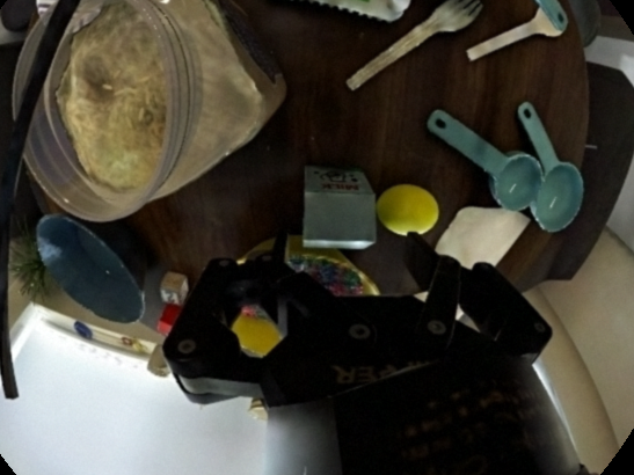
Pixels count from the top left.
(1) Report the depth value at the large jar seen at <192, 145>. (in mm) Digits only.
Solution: 87
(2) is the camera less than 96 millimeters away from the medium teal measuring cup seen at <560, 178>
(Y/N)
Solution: N
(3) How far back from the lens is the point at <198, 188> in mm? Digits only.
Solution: 235
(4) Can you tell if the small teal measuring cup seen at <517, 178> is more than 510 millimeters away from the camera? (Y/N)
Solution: N
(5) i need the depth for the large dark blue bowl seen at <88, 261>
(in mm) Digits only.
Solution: 279
